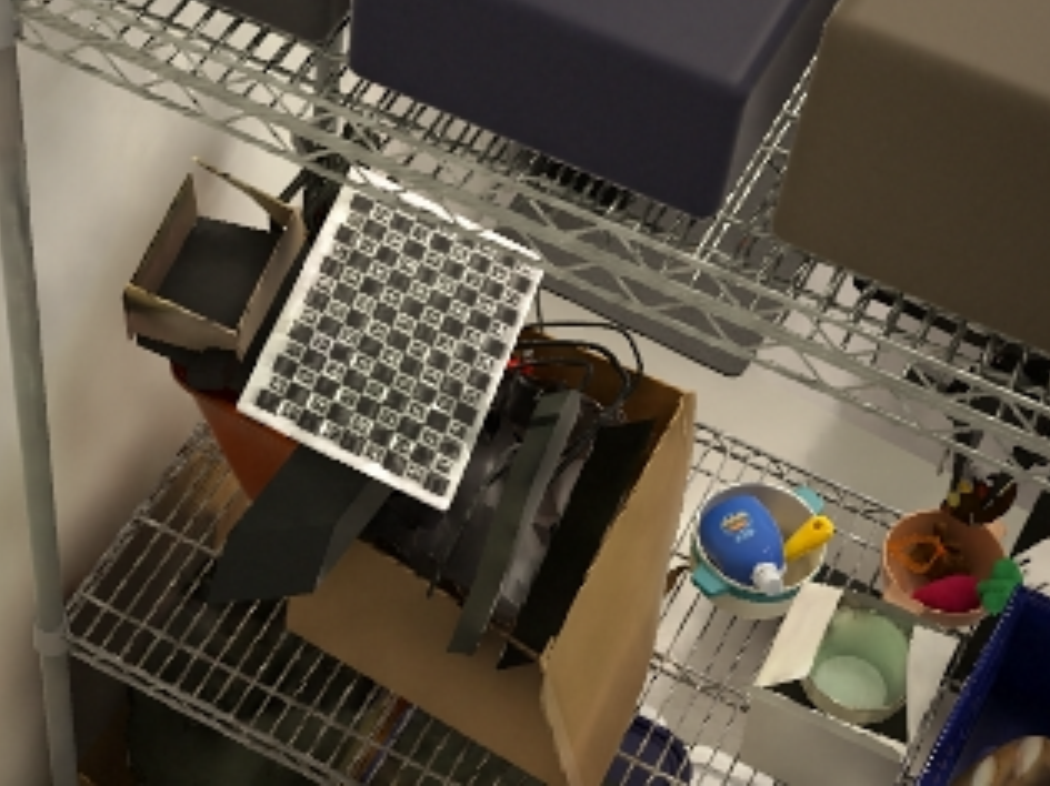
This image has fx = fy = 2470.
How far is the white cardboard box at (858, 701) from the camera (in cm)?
206.6
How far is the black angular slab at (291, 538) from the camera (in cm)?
211.0
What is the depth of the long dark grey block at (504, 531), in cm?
213.3
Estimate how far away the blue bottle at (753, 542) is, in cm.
240.0
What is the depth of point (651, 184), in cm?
151.6
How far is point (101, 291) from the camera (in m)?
2.273
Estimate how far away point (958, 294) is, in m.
1.461
